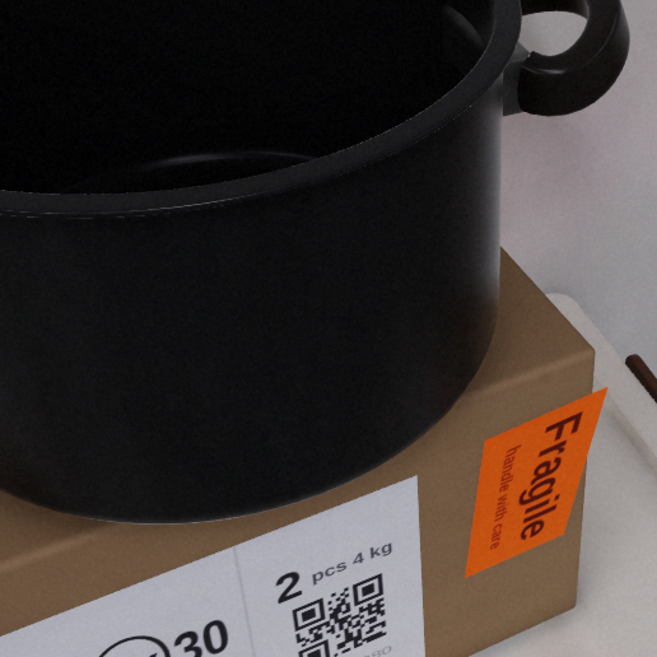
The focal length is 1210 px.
Can you tell how far the black cooking pot at <63, 196> is from the camera? Write numbers in words. three hundred thirty-four millimetres
If you measured straight from pixel <4, 320> to the black cooking pot at <63, 196> with a ruler, what would you get? Write numbers in words. fifty-three millimetres
Pixel <409, 520> is it farther from camera than pixel <420, 226>? yep
how far is pixel <420, 226> from pixel <409, 520> in real life
Write numbers in words. one hundred fifty-seven millimetres
Is the camera closer to pixel <476, 120> than to pixel <624, 47>? yep
Find out if pixel <4, 320> is farther than 600 millimetres from the camera nope
How far does pixel <400, 470> lie from the point of view of this shot? Write numbers in words. four hundred seventy-two millimetres
What is the Euclidean distance between pixel <513, 545> and pixel <624, 47>? Write numbers in words. two hundred twenty-one millimetres
